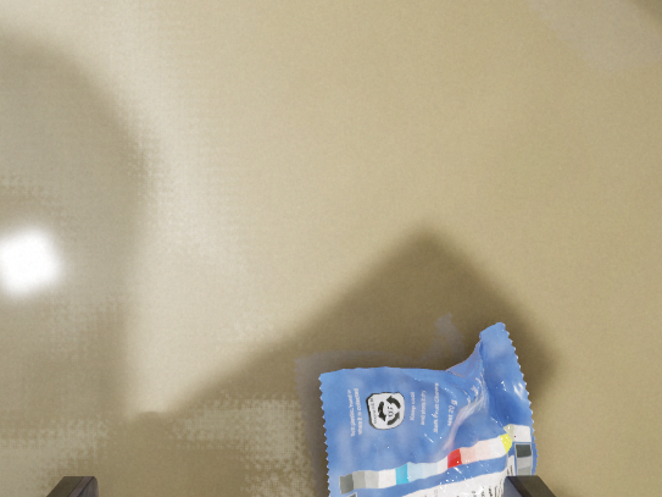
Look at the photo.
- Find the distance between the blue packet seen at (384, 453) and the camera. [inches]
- 8.6 inches
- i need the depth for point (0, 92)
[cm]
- 20.5 centimetres
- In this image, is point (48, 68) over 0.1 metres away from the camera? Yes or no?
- Yes
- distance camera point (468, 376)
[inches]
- 8.8 inches
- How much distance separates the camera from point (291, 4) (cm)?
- 23.0 centimetres
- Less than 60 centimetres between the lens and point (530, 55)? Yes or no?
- Yes
